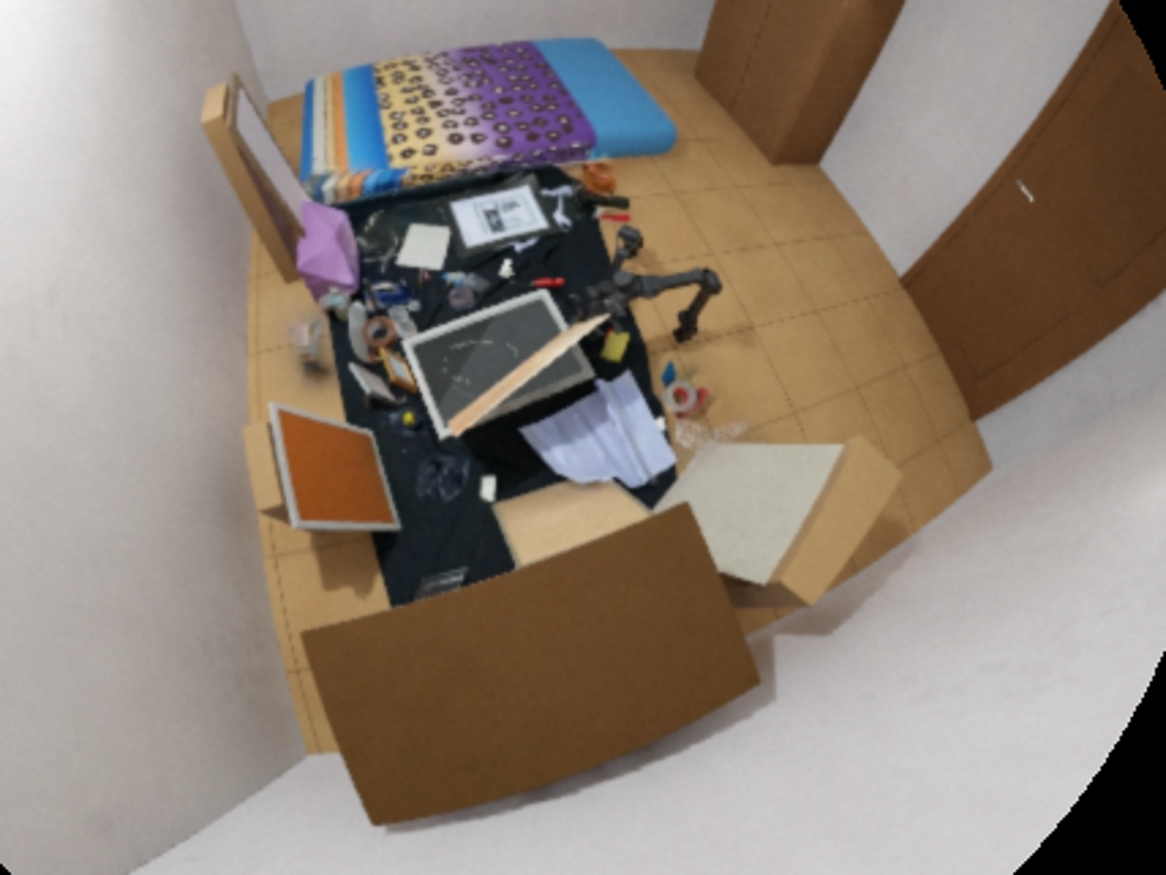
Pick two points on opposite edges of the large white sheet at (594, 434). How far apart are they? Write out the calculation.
Actual span ≈ 34.2 cm
Edge pixels: (575, 403), (624, 482)
Span in pixels = √((624 - 575)² + (482 - 403)²) = 93 px
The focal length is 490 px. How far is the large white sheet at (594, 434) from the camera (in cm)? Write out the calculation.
Distance = focal length × actual span / span in pixels = 490 × 34.2 / 93 = 180.2 cm
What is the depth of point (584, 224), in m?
2.20
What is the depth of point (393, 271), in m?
2.05
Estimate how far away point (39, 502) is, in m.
0.57
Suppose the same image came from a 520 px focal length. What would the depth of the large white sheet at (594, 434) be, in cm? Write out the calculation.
Distance = focal length × actual span / span in pixels = 520 × 34.2 / 93 = 191.2 cm
